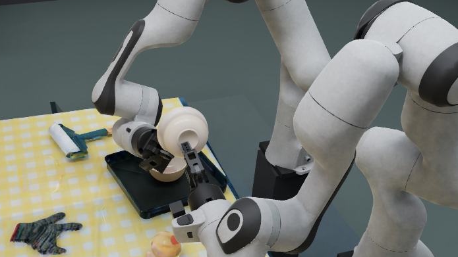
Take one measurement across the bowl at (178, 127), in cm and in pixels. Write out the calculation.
True size ≈ 11.5 cm
Edges: (157, 138), (207, 124)
Apparent size = √((207 - 157)² + (138 - 124)²) = 52 px
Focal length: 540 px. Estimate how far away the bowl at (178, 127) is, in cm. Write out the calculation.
Distance from the camera = focal length · true size / apparent size = 540 · 11.5 / 52 = 119.4 cm
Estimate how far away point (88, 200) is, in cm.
151.3
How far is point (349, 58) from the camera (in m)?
0.790
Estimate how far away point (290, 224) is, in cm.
96.7
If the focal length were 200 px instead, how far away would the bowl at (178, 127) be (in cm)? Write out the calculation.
Distance from the camera = focal length · true size / apparent size = 200 · 11.5 / 52 = 44.2 cm
